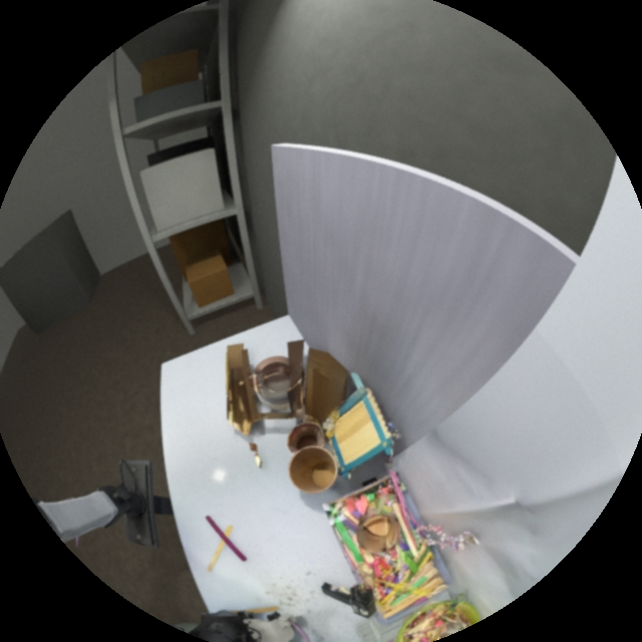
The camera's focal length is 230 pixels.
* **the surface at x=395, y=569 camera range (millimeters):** 236
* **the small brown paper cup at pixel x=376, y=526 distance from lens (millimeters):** 292
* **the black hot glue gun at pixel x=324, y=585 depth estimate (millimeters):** 232
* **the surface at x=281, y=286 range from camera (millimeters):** 840
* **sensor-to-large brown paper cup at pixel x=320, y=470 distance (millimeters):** 421
